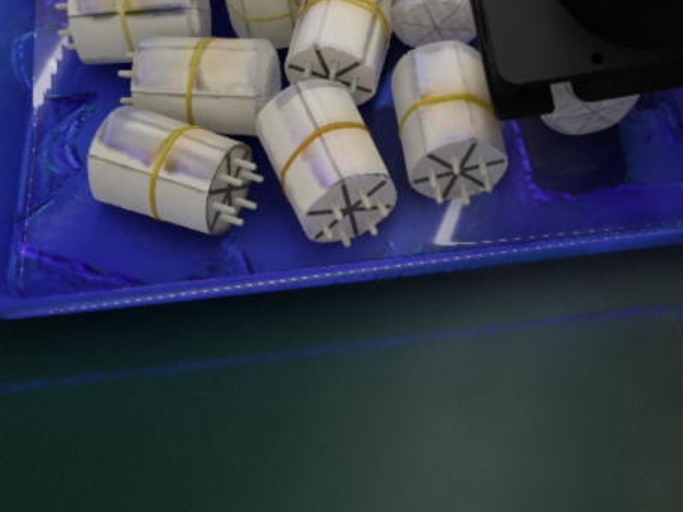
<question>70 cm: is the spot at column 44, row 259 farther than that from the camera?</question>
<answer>no</answer>
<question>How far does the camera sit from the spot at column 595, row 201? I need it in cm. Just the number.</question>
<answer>40.0</answer>
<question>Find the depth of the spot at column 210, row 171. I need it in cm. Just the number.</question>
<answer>37.6</answer>
